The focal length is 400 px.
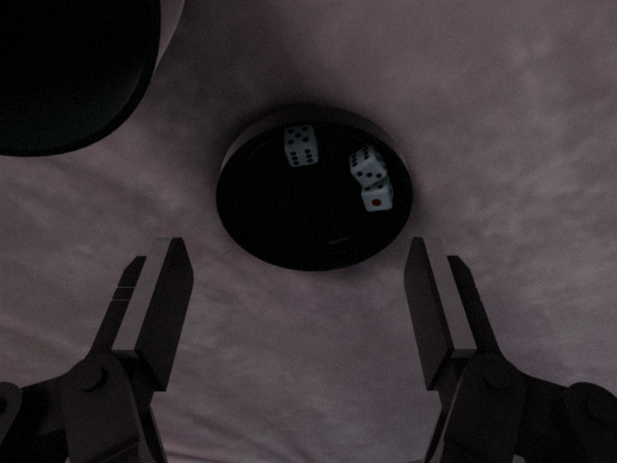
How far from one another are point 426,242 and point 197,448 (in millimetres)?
420

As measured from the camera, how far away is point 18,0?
116 millimetres

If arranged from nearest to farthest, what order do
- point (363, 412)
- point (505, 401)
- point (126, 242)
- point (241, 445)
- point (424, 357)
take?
point (505, 401) → point (424, 357) → point (126, 242) → point (363, 412) → point (241, 445)

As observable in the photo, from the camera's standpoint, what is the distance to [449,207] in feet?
0.62

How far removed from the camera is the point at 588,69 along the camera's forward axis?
0.14 meters

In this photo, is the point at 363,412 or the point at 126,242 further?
the point at 363,412

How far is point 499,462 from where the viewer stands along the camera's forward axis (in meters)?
0.07

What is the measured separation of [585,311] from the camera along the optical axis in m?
0.25

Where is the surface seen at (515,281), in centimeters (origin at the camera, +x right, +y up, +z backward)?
(11.8, -2.8, -22.9)

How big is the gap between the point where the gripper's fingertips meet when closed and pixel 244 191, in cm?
6.5

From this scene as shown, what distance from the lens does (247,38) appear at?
0.445ft

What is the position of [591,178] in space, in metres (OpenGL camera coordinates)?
(0.125, 0.024, -0.177)

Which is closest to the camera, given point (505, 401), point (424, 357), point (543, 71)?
point (505, 401)

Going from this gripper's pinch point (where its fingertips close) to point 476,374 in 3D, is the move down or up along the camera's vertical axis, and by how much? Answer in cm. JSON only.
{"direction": "down", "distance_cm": 2.2}

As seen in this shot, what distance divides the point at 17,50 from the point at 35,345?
236mm

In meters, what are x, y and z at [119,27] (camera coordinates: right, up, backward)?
(-0.057, 0.062, -0.122)

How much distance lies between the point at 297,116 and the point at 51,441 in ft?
0.38

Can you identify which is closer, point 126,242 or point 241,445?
point 126,242

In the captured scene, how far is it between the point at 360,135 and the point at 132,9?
87 millimetres

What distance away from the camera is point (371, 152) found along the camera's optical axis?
155mm

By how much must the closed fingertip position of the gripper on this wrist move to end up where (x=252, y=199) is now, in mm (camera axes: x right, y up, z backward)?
(-22, 22, -58)

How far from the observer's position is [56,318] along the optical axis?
0.25m

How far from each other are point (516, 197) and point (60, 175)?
204mm

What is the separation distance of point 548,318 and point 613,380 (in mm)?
124

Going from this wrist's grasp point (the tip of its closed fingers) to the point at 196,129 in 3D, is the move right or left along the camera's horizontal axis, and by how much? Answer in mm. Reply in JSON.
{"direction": "left", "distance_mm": 42}

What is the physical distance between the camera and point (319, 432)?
1.304 feet
